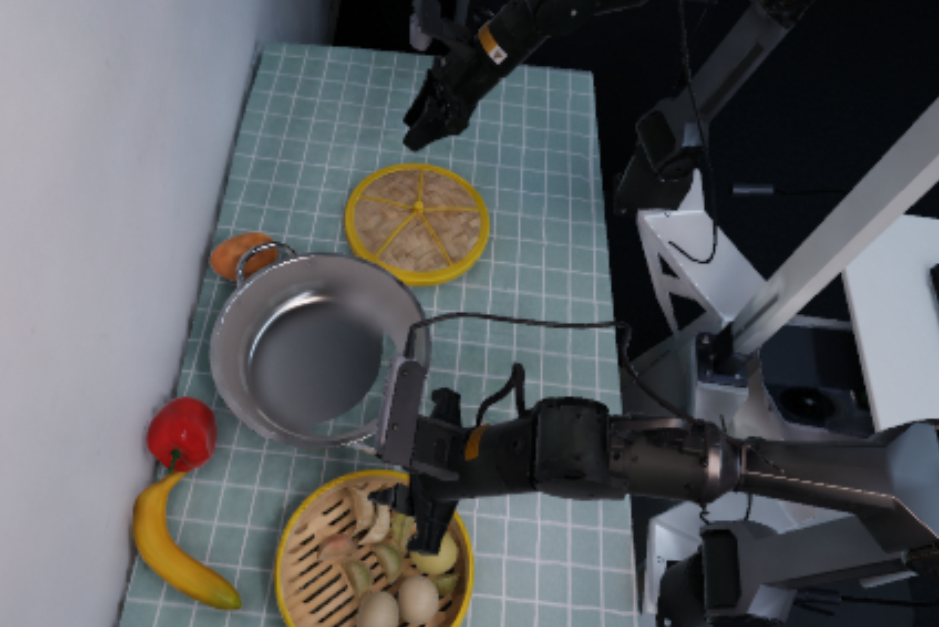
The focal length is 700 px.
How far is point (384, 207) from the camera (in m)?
1.06
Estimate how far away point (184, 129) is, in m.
0.91
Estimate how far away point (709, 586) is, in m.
0.71
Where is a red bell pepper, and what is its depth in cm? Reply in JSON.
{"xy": [191, 442], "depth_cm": 82.6}
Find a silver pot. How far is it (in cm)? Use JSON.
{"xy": [311, 346], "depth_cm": 97.2}
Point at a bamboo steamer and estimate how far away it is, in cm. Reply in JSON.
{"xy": [286, 574], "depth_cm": 80.4}
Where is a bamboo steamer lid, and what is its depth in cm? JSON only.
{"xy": [417, 218], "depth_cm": 104.9}
